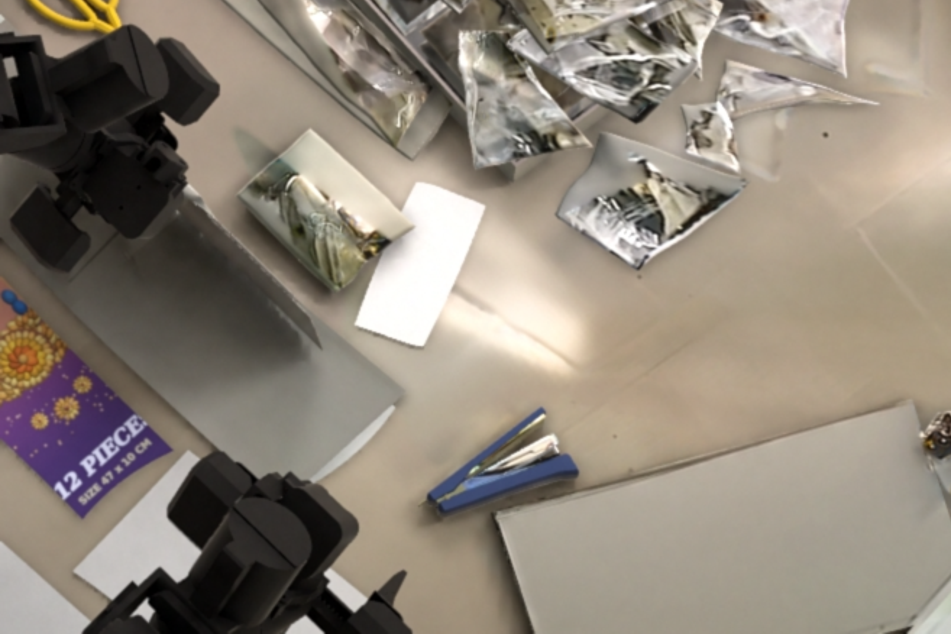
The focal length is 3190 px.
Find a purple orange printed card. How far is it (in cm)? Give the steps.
Location: (96, 421)
Opposite edges: (6, 444), (85, 364)
Size in the image = √((85 − 6)² + (444 − 364)²) = 112 px
Real size ≈ 8.8 cm
Distance = focal length × real size ÷ size in the image = 3190 × 8.8 ÷ 112 = 250.6 cm
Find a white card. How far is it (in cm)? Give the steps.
Location: (411, 316)
Opposite edges: (388, 337), (450, 192)
Size in the image = √((450 − 388)² + (337 − 192)²) = 158 px
Real size ≈ 13.4 cm
Distance = focal length × real size ÷ size in the image = 3190 × 13.4 ÷ 158 = 270.5 cm
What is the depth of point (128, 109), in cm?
222.2
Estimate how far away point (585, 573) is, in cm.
248.1
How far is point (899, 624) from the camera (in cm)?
248.7
